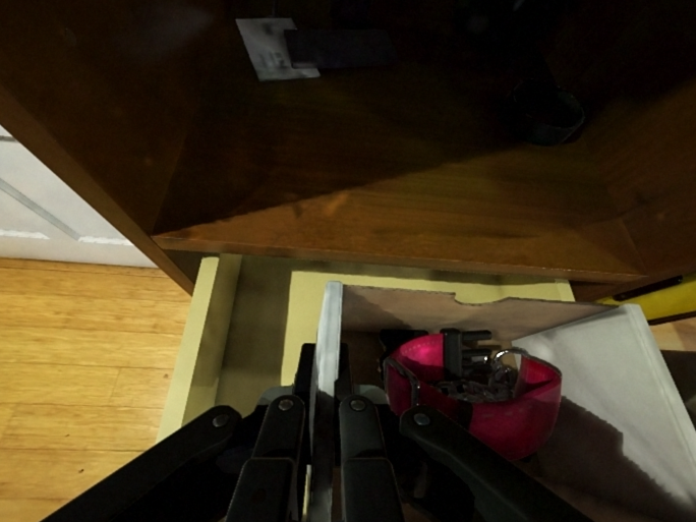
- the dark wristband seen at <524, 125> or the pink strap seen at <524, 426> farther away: dark wristband
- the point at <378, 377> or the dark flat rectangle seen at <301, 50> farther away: dark flat rectangle seen at <301, 50>
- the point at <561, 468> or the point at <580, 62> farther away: point at <580, 62>
